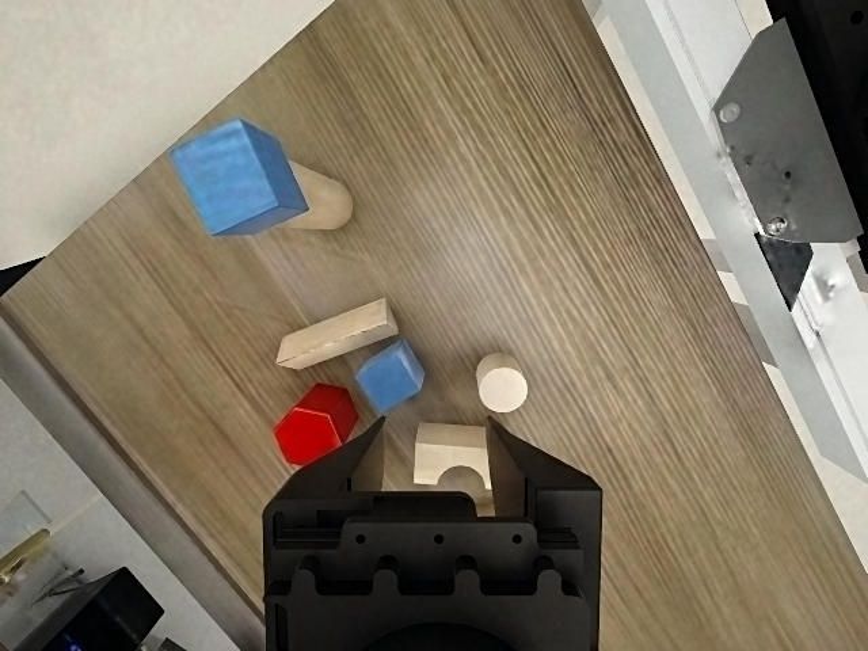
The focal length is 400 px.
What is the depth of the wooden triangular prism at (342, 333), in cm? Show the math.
True span ~ 7.7 cm
Endpoints: (278, 357), (393, 314)
Span in pixels = sqrt((393 - 278)**2 + (357 - 314)**2) = 123 px
Distance from the camera = focal length * true span / span in pixels = 400 * 7.7 / 123 = 25.0 cm
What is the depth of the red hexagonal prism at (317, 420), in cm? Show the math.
True span ~ 5.2 cm
Endpoints: (278, 442), (352, 401)
Span in pixels = sqrt((352 - 278)**2 + (442 - 401)**2) = 85 px
Distance from the camera = focal length * true span / span in pixels = 400 * 5.2 / 85 = 24.5 cm
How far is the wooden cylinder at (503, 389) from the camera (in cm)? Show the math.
True span ~ 3.8 cm
Endpoints: (488, 355), (512, 410)
Span in pixels = sqrt((512 - 488)**2 + (410 - 355)**2) = 60 px
Distance from the camera = focal length * true span / span in pixels = 400 * 3.8 / 60 = 25.3 cm
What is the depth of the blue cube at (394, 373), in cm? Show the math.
True span ~ 3.9 cm
Endpoints: (366, 392), (417, 360)
Span in pixels = sqrt((417 - 366)**2 + (392 - 360)**2) = 60 px
Distance from the camera = focal length * true span / span in pixels = 400 * 3.9 / 60 = 26.0 cm
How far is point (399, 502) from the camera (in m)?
0.12
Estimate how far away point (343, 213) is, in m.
0.23
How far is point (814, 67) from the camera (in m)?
0.21
